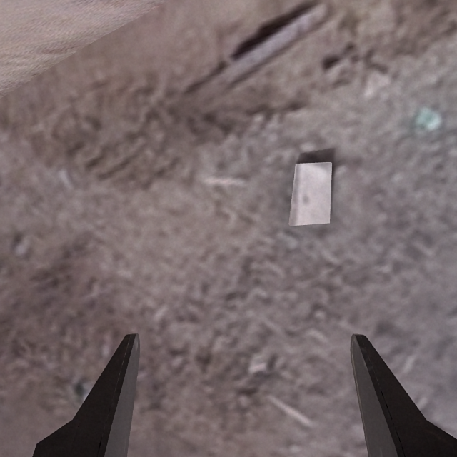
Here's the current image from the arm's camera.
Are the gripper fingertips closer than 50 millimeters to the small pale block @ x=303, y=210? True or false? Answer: false
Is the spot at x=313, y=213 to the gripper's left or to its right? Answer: right
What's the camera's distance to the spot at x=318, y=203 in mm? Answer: 218
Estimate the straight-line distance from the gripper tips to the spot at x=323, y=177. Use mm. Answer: 105
